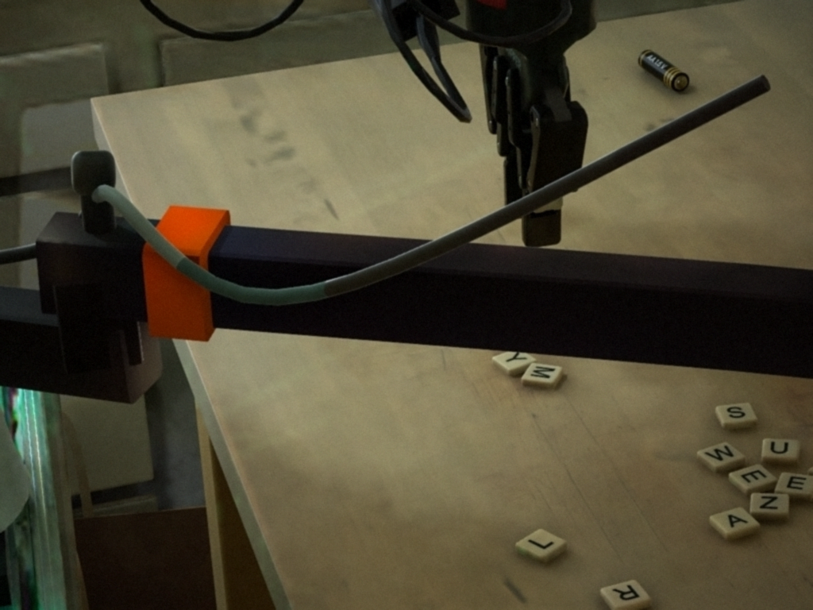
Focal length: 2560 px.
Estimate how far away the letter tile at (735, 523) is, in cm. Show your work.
True size ~ 2.0 cm
Edges: (715, 529), (753, 518)
Size in the image = sqrt((753 - 715)**2 + (529 - 518)**2) = 40 px
Distance = focal length * true size / size in the image = 2560 * 2.0 / 40 = 128.0 cm
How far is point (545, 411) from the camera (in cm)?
138.4
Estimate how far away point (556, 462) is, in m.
1.337
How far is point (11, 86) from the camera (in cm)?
216.7
